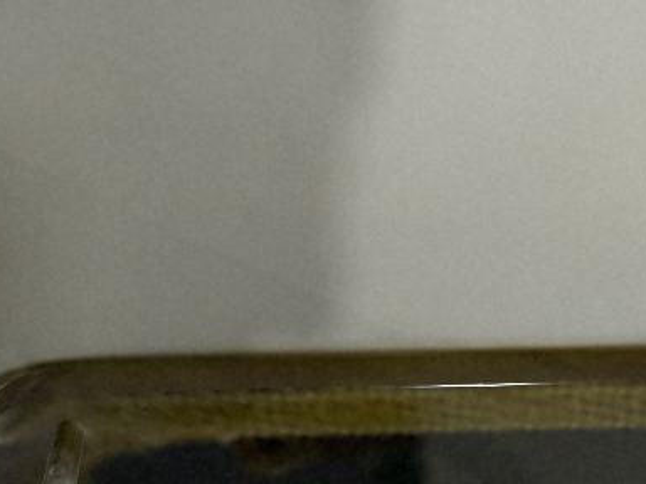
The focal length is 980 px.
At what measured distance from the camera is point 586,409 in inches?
6.77

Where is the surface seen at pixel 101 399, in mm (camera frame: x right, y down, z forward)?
(-37, 26, 164)

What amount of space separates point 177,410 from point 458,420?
0.049 metres

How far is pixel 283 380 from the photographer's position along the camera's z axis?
0.166 meters

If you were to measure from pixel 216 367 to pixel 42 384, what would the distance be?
29 millimetres

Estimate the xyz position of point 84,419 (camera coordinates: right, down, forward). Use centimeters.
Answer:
(-4.0, 3.0, 16.6)

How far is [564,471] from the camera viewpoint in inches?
7.15

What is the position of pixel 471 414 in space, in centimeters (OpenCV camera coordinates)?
(2.6, 3.0, 17.1)

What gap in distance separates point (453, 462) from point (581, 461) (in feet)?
0.078

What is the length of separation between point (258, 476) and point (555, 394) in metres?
0.055

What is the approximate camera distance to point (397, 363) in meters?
0.170

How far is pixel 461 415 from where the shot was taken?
171mm

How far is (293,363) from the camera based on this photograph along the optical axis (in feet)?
0.555

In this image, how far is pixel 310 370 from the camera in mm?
168

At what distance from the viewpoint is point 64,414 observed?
0.165 metres

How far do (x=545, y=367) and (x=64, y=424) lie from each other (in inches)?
3.24

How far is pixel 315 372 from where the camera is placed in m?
0.168

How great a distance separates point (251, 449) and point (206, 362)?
0.018m
